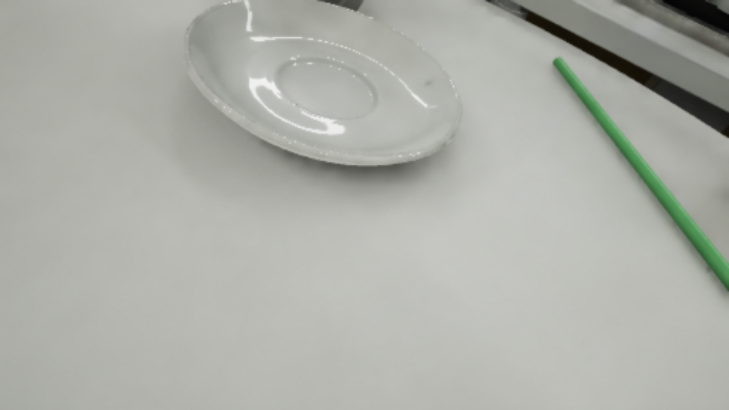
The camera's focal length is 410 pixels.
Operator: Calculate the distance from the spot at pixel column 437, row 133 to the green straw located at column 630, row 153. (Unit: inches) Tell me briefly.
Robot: Just about 6.2 inches.
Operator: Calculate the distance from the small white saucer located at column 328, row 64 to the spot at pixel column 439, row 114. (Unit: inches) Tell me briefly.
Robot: Just about 2.8 inches.
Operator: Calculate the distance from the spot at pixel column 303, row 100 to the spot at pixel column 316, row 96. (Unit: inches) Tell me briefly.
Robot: Just about 0.3 inches.
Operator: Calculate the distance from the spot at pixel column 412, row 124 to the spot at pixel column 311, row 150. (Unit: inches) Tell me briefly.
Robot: Just about 3.0 inches.
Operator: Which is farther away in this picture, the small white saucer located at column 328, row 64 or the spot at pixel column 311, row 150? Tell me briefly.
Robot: It's the small white saucer located at column 328, row 64.
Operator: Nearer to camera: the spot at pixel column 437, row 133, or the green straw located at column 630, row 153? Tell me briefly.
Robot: The spot at pixel column 437, row 133 is nearer.
